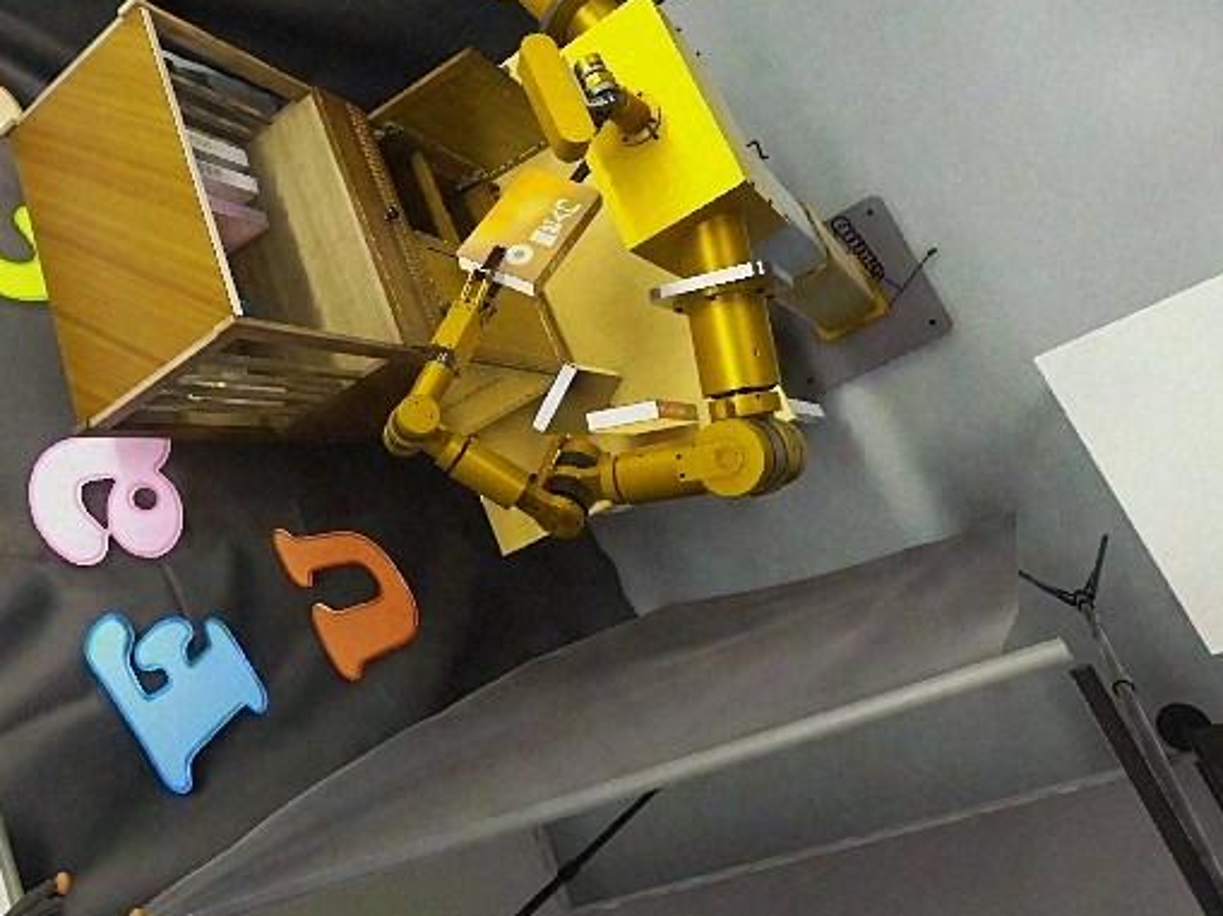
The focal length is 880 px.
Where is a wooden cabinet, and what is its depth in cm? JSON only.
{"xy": [159, 280], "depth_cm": 125.8}
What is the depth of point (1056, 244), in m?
2.31
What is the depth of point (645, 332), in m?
2.05
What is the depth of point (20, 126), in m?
1.46
